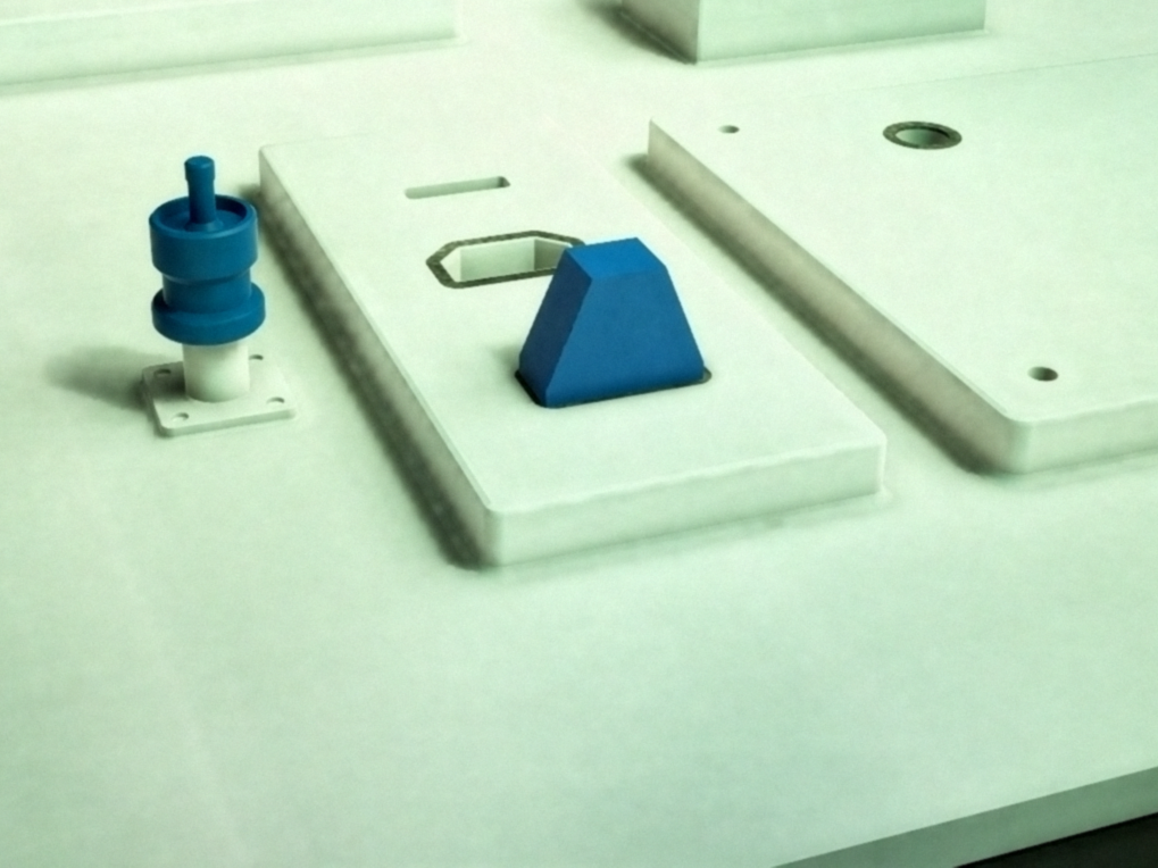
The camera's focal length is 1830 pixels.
In the real world, how wide is the small blue block at pixel (605, 331), in cm? Roughly is fine. Digits only. -> 2
Report the depth value at the small blue block at pixel (605, 331). Answer in cm. Roughly is fine. Digits only. -> 22
